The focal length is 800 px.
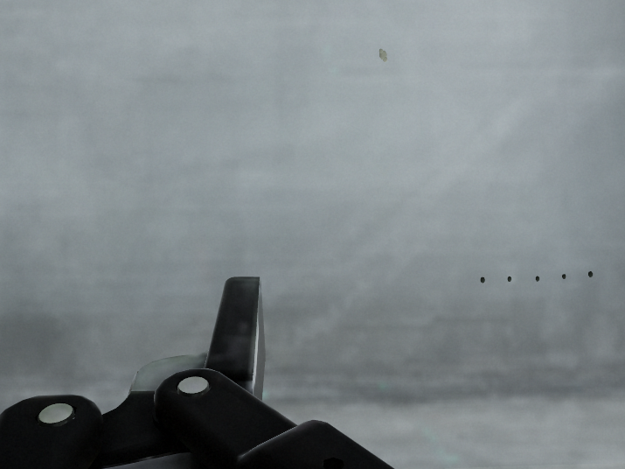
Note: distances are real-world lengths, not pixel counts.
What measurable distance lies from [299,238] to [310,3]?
11.2 cm

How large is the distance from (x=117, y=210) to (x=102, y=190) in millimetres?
12

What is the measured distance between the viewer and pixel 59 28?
381mm

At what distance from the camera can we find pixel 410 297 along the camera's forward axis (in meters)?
0.377

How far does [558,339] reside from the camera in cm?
37.6

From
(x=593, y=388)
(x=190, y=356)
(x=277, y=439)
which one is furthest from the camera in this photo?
(x=593, y=388)

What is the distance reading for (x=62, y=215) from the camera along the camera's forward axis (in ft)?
1.242

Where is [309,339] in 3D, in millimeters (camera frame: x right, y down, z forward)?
(-2, 50, 377)

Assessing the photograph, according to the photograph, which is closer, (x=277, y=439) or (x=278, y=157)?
(x=277, y=439)

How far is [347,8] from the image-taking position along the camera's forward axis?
0.381m

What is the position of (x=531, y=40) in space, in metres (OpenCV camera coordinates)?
(0.104, -0.092, 0.380)

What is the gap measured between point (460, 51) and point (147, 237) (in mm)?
173

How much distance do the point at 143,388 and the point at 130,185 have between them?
0.266 meters

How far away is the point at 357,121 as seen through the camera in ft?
1.245

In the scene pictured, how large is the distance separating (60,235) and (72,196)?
20 mm

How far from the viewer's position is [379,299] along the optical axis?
37.7 centimetres

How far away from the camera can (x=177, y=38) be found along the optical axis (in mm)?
381

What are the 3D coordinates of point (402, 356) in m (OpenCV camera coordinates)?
(0.042, 0.057, 0.376)

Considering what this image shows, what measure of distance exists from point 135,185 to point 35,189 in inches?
1.87

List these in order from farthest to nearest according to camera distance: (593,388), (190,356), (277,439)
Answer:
(593,388), (190,356), (277,439)

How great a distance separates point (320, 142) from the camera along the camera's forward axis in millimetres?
379

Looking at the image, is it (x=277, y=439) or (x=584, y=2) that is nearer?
(x=277, y=439)
